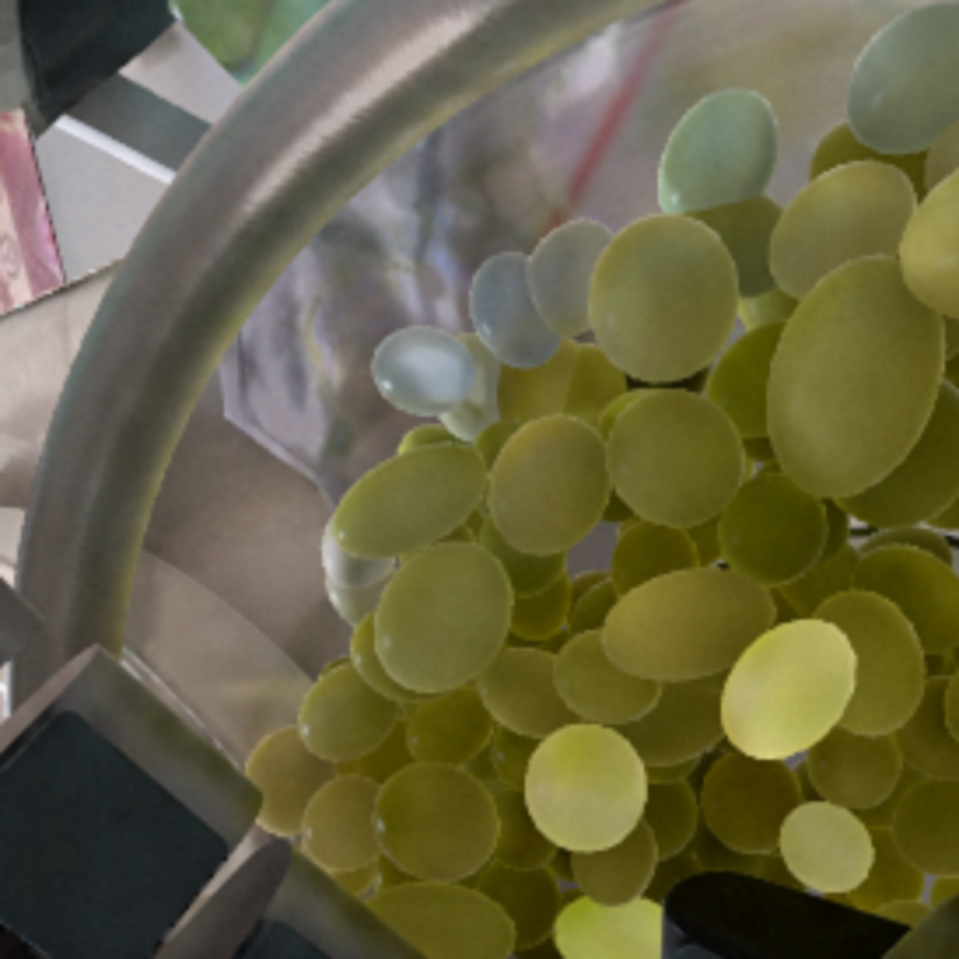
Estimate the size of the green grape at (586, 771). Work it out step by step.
Real size ≈ 1.9 cm
Edge pixels: (586, 725), (586, 850)
Apparent size = 850 − 725 = 125 px
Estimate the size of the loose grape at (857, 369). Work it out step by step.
Real size ≈ 2.6 cm
Edge pixels: (799, 486), (902, 280)
Apparent size = √((902 − 799)² + (486 − 280)²) = 230 px
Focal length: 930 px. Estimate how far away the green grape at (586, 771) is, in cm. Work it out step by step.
Distance from the camera = focal length × real size ÷ apparent size = 930 × 1.9 ÷ 125 = 14.1 cm
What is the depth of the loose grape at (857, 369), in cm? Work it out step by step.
Distance from the camera = focal length × real size ÷ apparent size = 930 × 2.6 ÷ 230 = 10.5 cm
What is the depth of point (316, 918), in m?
0.100
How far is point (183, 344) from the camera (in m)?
0.127
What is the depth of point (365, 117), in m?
0.104
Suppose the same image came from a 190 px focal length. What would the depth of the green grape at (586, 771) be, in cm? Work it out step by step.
Distance from the camera = focal length × real size ÷ apparent size = 190 × 1.9 ÷ 125 = 2.9 cm
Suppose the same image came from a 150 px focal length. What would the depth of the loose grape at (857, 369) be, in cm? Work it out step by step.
Distance from the camera = focal length × real size ÷ apparent size = 150 × 2.6 ÷ 230 = 1.7 cm
